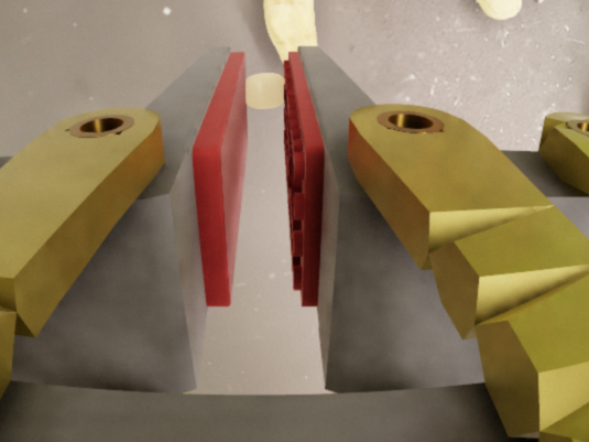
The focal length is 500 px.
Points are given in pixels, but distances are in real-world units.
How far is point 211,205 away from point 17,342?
0.086ft

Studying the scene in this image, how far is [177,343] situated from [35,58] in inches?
4.80

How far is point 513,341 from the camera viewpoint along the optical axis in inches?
0.76

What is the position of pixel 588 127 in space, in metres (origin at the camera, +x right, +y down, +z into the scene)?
(0.030, -0.009, 0.045)

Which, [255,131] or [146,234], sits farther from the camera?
[255,131]

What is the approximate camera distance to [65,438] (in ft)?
0.064

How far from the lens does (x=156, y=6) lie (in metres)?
0.126

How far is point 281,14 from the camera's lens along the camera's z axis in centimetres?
11.5

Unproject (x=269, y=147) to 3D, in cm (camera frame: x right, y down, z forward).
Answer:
(-0.8, -2.2, 14.9)

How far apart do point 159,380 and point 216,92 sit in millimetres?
42

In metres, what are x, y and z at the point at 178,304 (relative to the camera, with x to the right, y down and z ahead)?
(-0.011, 0.008, 0.045)

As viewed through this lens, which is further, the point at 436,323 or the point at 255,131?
the point at 255,131

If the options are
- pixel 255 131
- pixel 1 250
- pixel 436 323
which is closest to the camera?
pixel 1 250

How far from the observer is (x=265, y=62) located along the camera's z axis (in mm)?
136

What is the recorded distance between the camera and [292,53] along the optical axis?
0.097 m

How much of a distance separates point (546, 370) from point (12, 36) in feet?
0.513

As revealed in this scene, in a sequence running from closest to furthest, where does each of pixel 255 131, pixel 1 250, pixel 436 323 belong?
pixel 1 250 < pixel 436 323 < pixel 255 131

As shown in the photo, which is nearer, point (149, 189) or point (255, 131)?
point (149, 189)

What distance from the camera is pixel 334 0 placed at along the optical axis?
128 millimetres

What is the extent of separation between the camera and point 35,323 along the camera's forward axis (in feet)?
0.078

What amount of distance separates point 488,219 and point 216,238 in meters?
0.035

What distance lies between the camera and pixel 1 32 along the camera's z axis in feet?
0.412
